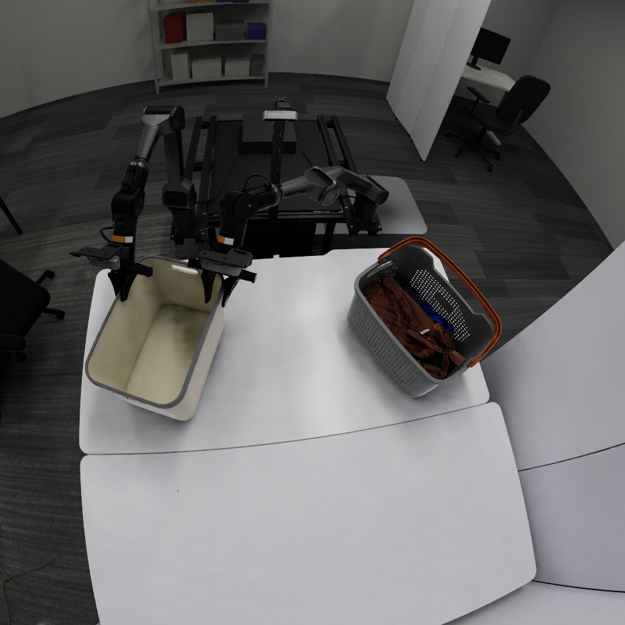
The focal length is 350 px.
From where the picture was taken, the grey perforated basket at (403, 256) is about 973 millimetres away.
Seen from the camera, the point at (258, 581) lies at a depth of 642 millimetres.
Measured in 3D, the distance from the point at (258, 581) to the grey perforated basket at (403, 256) is 951 millimetres.
The direct distance between the point at (352, 488) and the point at (544, 555) works out to 680 millimetres.
Taking depth into account, the point at (108, 304) and the point at (521, 557) are 1469 millimetres apart.
